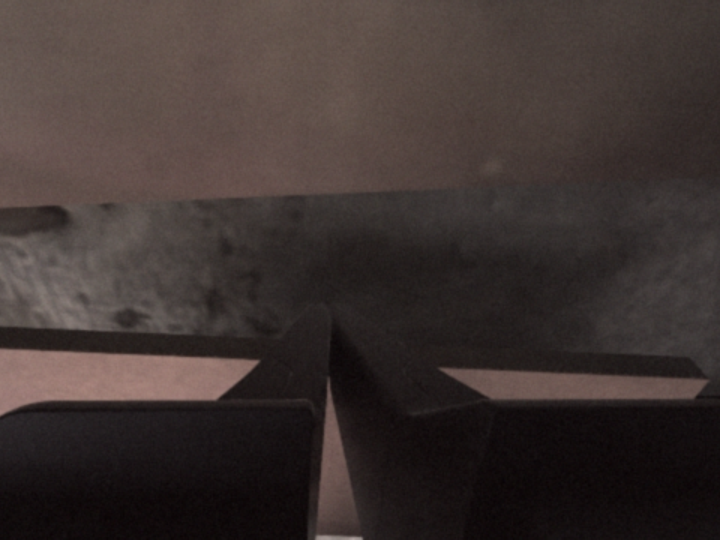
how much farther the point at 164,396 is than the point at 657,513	2.9 inches
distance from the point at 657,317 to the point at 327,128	6.1 inches
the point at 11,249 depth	5.6 inches
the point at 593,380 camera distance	4.8 inches
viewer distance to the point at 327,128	3.9 inches
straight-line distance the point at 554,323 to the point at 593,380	2.5 inches
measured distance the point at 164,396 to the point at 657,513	4.3 inches
